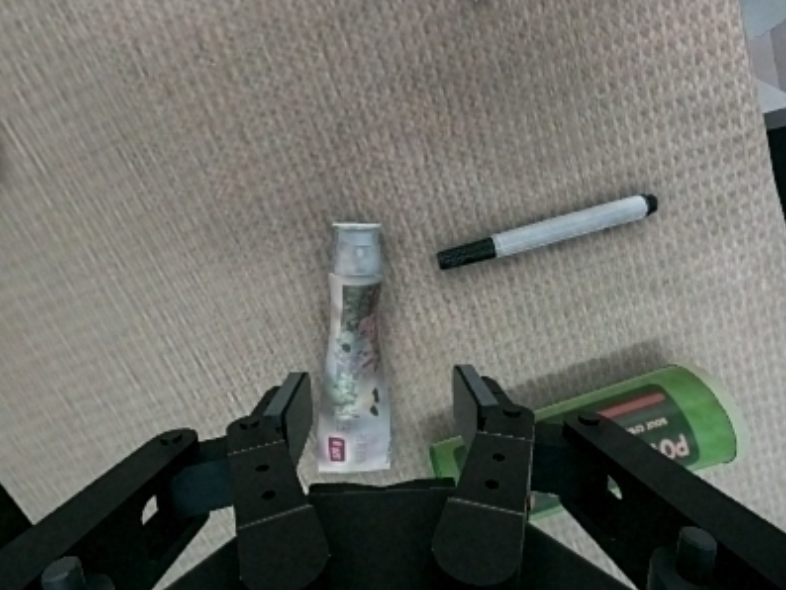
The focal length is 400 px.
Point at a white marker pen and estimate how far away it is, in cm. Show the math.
Location: (519, 242)
Opposite edges: (495, 246), (656, 202)
Size in pixels = sqrt((656 - 495)^2 + (246 - 202)^2) = 167 px
Real size: about 10.6 cm
Depth = focal length * real size / size in pixels = 400 * 10.6 / 167 = 25.4 cm
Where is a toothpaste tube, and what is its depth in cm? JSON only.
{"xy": [359, 262], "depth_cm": 24.1}
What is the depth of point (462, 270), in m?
0.281
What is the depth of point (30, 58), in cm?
24.9
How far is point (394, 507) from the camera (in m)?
0.077
